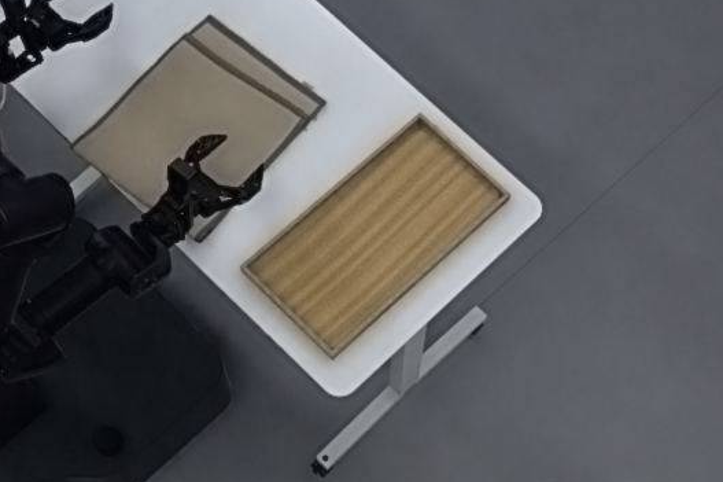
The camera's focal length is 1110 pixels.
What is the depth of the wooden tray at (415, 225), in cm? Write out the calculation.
True size ~ 48.0 cm
Edge pixels: (289, 310), (459, 156)
Size in the image = sqrt((459 - 289)**2 + (310 - 156)**2) = 229 px
Depth = focal length * true size / size in the image = 1110 * 48.0 / 229 = 232.7 cm
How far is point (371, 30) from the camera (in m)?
3.320
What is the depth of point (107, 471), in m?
2.543
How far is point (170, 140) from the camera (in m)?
2.268
